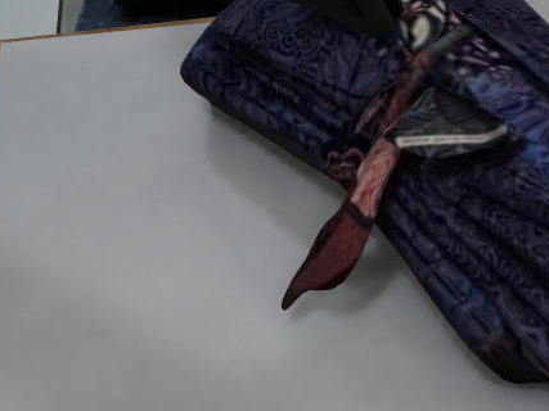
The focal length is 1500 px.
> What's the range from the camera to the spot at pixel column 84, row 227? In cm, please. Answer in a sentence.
It's 83.2 centimetres away.
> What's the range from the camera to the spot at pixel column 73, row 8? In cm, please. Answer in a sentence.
It's 113.0 centimetres away.
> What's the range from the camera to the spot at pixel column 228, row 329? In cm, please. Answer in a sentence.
It's 77.1 centimetres away.
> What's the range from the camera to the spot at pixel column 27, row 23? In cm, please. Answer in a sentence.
It's 220.0 centimetres away.
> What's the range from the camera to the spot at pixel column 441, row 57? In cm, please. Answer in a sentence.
It's 73.6 centimetres away.
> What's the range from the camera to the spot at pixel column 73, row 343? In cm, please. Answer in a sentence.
It's 77.8 centimetres away.
